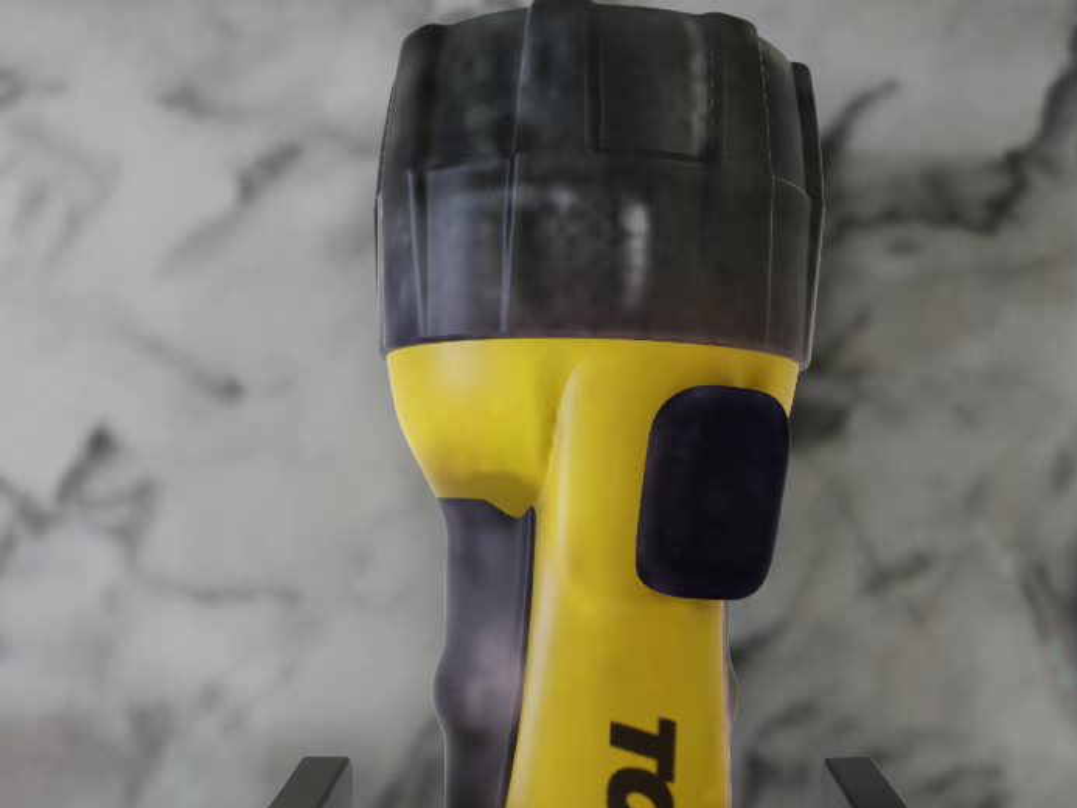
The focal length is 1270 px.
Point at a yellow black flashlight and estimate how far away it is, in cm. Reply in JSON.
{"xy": [555, 185], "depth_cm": 15.9}
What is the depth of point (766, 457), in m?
0.166
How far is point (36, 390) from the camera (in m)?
0.230
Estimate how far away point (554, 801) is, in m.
0.165
